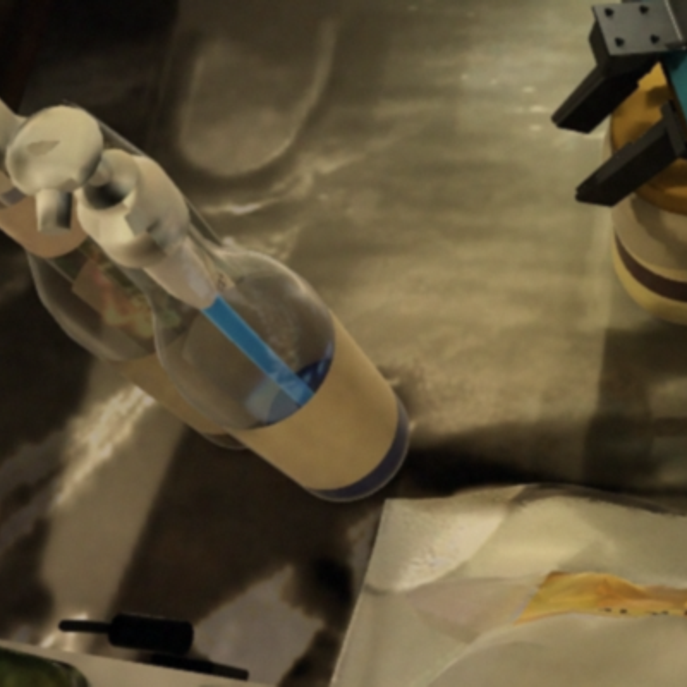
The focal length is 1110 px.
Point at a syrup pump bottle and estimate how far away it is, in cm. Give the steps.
Pixel: (289, 363)
Endpoints: (194, 408), (326, 305)
Size in pixels = sqrt((326 - 194)^2 + (408 - 305)^2) = 167 px
Real size: about 7.5 cm
Depth = focal length * real size / size in pixels = 1110 * 7.5 / 167 = 49.9 cm
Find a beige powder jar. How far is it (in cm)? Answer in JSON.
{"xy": [670, 253], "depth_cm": 58.6}
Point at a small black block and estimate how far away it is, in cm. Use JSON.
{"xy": [129, 627], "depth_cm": 49.9}
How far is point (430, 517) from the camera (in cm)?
63.7
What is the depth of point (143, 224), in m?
0.387
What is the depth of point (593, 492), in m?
0.619
